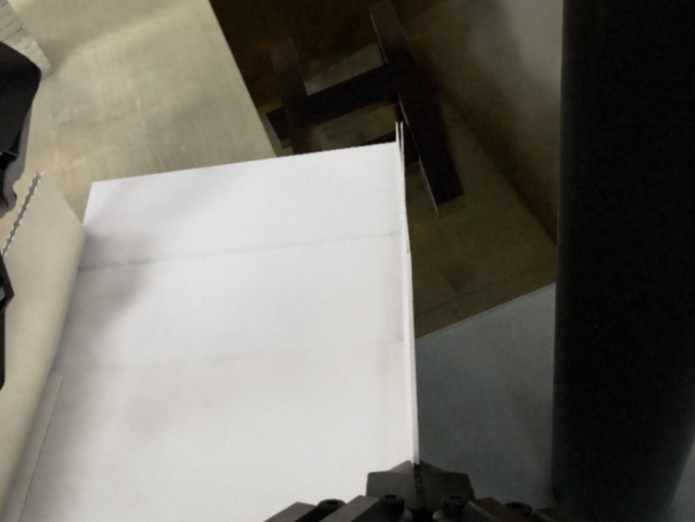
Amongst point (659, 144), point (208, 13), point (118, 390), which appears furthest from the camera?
point (208, 13)

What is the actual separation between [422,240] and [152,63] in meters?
1.044

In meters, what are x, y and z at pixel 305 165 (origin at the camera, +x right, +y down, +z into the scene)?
(-0.020, -0.045, 0.351)

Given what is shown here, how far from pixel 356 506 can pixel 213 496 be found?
0.438ft

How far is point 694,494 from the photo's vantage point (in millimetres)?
805

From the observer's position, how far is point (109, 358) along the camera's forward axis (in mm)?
316

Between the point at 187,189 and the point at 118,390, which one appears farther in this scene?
the point at 187,189

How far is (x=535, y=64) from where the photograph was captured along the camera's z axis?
1.783 meters

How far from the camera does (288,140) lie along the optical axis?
5.002ft

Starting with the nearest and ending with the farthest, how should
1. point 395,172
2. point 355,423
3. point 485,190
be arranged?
point 355,423
point 395,172
point 485,190

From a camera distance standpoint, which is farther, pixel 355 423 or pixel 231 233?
pixel 231 233

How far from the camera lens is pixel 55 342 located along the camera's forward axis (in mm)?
324

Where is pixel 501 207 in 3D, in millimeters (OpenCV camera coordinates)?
(307, -106, 1480)

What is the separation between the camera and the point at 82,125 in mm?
434

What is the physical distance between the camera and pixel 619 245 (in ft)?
1.456

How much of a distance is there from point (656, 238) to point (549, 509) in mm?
317

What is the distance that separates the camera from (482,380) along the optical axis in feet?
3.096

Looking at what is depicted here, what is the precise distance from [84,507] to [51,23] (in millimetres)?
373

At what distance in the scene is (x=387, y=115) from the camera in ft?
5.682

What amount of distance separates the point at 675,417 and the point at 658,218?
0.242 metres

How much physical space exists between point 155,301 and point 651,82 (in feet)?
0.824

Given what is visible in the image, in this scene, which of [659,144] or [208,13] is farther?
[208,13]

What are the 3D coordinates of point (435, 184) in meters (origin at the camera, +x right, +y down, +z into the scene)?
(0.160, -0.139, 1.351)
